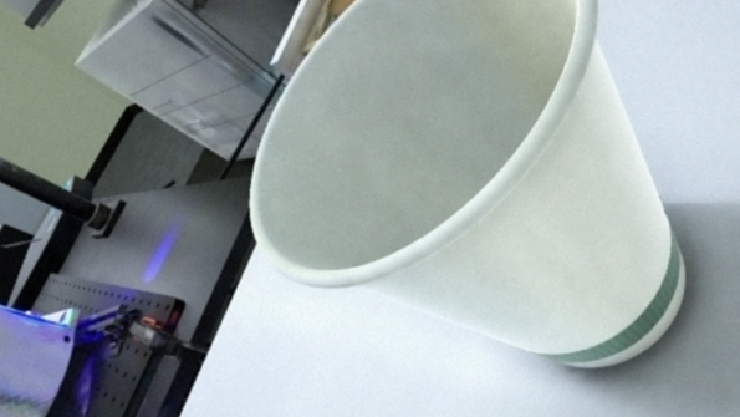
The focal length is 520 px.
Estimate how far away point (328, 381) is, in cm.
23.6
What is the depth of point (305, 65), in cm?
14.1
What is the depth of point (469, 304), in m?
0.105
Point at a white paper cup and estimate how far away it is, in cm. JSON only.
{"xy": [505, 106], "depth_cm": 15.8}
